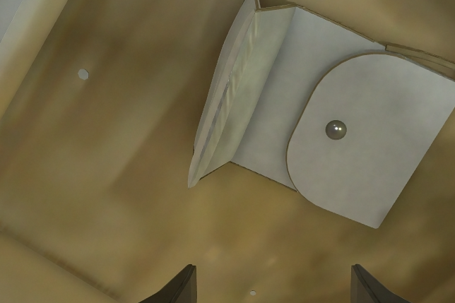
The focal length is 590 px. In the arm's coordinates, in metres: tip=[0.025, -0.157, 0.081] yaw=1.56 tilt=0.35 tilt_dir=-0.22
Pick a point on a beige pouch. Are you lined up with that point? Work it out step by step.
Beige pouch: pixel (258, 115)
Where the gripper would land: (292, 120)
Offset right in the image: about -0.018 m
Offset up in the image: about 0.002 m
Image right, in the arm's axes = (cos(yaw), sin(yaw)) = (cos(1.56), sin(1.56)) = (0.011, 1.000)
Image up, in the arm's axes = (-sin(yaw), cos(yaw)) = (-1.000, 0.011)
Move = offset right * image right + offset up * image up = -0.018 * (0.011, 1.000) + 0.002 * (-1.000, 0.011) = (-0.002, -0.018) m
Goal = tip + move = (0.025, -0.157) + (-0.002, -0.018) = (0.023, -0.175) m
Distance to move = sqrt((-0.002)^2 + (-0.018)^2) = 0.018 m
Lined up (within 0.02 m)? 0.018 < 0.02, so yes
